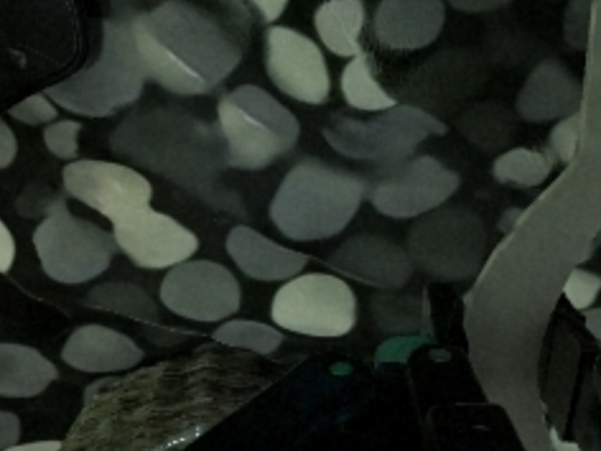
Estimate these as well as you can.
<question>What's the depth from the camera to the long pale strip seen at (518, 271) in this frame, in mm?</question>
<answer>137 mm.</answer>
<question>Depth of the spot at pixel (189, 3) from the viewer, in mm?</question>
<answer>279 mm.</answer>
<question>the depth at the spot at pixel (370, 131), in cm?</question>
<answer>30.4 cm.</answer>
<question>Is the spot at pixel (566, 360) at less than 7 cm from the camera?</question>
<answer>No.</answer>
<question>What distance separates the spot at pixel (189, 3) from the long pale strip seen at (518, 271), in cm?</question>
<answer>19.6 cm.</answer>
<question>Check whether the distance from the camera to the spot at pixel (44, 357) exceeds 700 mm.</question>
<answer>No.</answer>
